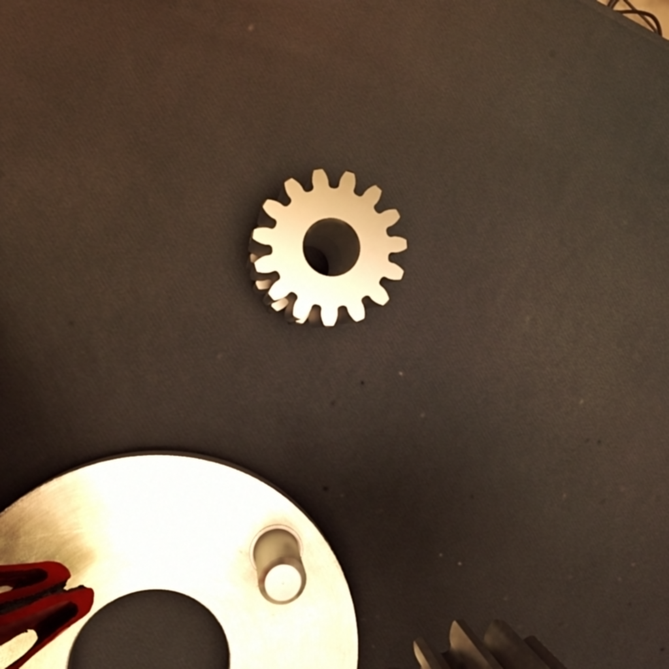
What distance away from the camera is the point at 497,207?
217 mm

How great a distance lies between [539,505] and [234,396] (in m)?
0.12

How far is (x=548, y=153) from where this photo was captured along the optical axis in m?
0.22

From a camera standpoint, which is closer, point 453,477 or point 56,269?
point 56,269

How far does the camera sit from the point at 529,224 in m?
0.22

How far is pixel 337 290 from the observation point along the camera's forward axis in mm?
154

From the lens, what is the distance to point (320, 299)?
154 millimetres

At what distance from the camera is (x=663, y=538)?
0.751 ft

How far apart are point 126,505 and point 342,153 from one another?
0.14 meters

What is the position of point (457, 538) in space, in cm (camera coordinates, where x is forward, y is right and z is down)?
(21.4, 4.5, 7.5)

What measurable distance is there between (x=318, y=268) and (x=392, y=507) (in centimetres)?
9.0

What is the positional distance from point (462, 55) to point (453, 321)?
9.8cm

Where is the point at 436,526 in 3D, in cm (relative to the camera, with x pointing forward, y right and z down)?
(21.3, 3.7, 7.0)

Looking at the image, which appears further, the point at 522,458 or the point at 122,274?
the point at 522,458

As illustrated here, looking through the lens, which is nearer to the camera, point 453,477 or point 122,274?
point 122,274

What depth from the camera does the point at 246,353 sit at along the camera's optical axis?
0.20 meters

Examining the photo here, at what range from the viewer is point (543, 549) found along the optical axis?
0.722 feet

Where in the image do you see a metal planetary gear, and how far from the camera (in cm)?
(337, 291), 15.4 cm
